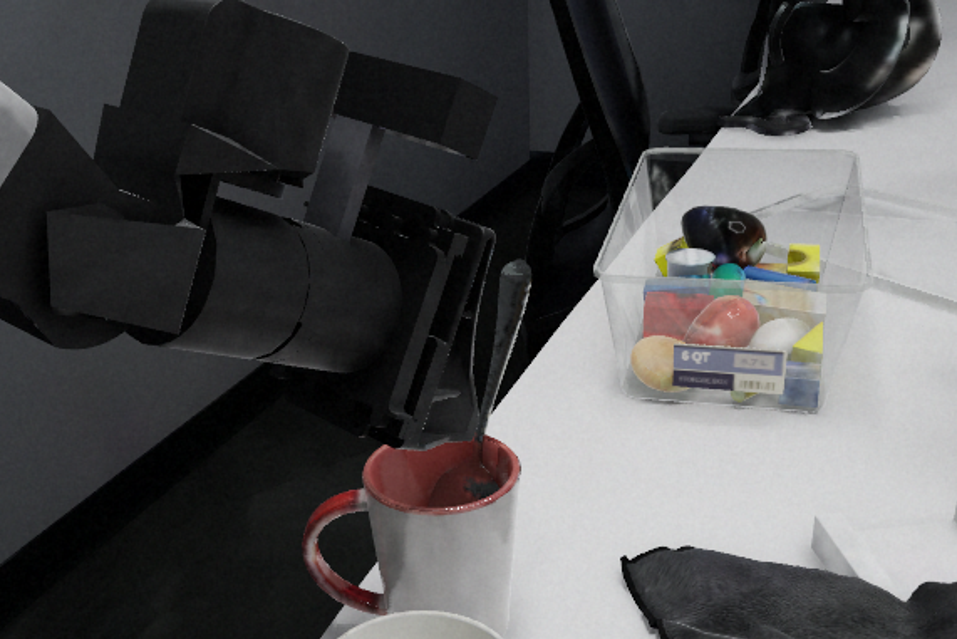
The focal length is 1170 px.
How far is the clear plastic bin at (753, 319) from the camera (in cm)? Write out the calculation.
True size ~ 19.6 cm
Edge pixels: (596, 276), (872, 281)
Apparent size = sqrt((872 - 596)**2 + (281 - 276)**2) = 276 px
Depth = focal length * true size / apparent size = 1170 * 19.6 / 276 = 83.1 cm
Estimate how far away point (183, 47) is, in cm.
38.4
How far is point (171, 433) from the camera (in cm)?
228.2
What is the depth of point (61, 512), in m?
2.032
